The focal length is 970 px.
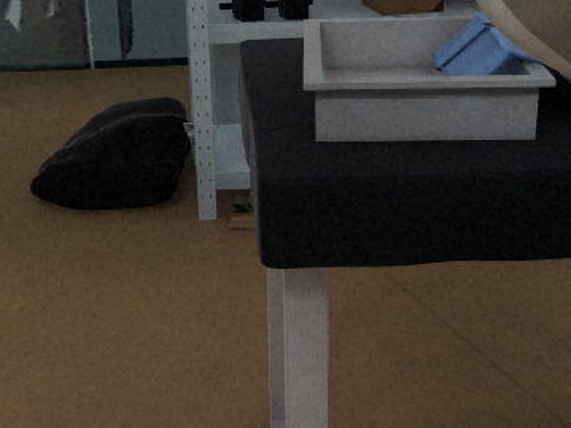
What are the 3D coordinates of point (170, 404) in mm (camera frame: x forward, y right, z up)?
(1966, -233, -388)

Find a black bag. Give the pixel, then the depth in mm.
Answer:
(153, 171), 2952 mm

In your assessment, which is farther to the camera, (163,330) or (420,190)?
(163,330)

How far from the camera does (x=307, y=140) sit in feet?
3.697

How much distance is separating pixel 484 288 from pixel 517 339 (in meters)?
0.247

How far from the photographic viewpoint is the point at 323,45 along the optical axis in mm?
1396

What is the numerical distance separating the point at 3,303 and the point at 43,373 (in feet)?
1.201

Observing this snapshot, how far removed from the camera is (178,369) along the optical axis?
2.087m

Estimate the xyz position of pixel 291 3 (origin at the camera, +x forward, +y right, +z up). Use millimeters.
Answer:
(2624, 17, 574)

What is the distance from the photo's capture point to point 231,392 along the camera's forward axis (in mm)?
2008

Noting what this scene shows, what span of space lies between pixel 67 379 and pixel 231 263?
646mm

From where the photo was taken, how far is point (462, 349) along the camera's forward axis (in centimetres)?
215.8

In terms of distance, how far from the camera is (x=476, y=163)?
1.048m

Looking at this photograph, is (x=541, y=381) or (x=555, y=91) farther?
(x=541, y=381)

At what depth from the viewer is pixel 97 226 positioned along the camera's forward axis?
2.804 metres

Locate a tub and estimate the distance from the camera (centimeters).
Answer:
(347,69), 140.9 centimeters

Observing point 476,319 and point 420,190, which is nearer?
point 420,190

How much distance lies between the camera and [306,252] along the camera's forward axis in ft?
3.403

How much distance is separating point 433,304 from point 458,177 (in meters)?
1.366
